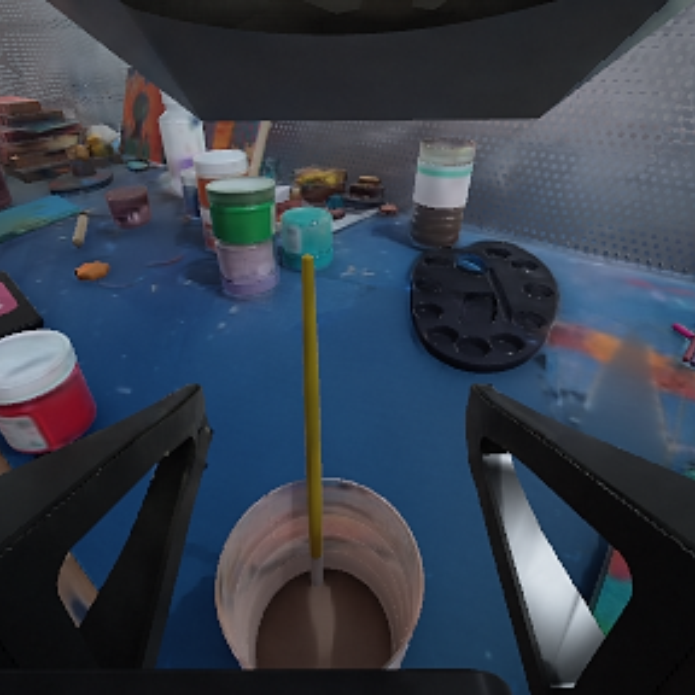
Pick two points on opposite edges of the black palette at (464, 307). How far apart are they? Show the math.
True size ≈ 13.6 cm
Edge pixels: (410, 307), (557, 307)
Apparent size = 557 - 410 = 147 px
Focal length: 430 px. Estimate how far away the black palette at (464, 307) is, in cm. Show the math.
Depth = focal length · true size / apparent size = 430 · 13.6 / 147 = 39.8 cm
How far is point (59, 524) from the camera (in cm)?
5.4
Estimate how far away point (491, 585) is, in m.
0.213
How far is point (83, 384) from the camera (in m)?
0.289
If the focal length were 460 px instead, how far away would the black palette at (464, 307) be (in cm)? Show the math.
Depth = focal length · true size / apparent size = 460 · 13.6 / 147 = 42.6 cm
